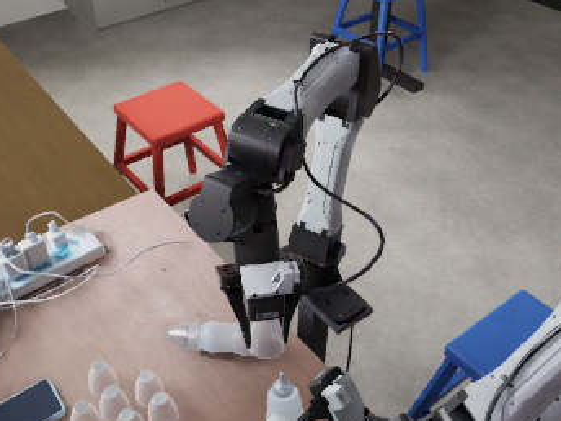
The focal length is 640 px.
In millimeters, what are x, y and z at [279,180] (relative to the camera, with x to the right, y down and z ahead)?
(-1, -35, 736)

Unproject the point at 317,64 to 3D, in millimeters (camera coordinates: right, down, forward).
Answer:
(47, -190, 837)

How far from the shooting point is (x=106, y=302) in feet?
3.658

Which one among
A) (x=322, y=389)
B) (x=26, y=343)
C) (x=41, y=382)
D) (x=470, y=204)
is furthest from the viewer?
(x=470, y=204)

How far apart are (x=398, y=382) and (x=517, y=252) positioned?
0.742 meters

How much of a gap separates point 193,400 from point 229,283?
1.001 feet

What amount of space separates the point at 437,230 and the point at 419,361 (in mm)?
604

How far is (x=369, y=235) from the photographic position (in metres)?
2.360

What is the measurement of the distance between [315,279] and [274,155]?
43.7 centimetres

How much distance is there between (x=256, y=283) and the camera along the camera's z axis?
713 mm

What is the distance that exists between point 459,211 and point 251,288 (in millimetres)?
1908

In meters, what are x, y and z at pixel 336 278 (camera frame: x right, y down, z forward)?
(0.100, 0.121, 1.159)

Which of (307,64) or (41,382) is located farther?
(41,382)

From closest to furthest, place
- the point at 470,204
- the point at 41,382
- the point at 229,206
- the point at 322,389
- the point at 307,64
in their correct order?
the point at 229,206 < the point at 322,389 < the point at 307,64 < the point at 41,382 < the point at 470,204

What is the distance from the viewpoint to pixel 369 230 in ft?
7.809

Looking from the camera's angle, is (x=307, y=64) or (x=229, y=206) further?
(x=307, y=64)

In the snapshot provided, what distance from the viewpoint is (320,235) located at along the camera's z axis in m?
1.029

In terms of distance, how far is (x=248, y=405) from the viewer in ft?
3.180

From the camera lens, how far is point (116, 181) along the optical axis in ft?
4.536

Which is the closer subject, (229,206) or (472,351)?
(229,206)

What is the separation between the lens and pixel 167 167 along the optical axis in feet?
8.700

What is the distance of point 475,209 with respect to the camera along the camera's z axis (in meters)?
2.486

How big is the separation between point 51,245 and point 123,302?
0.179 meters
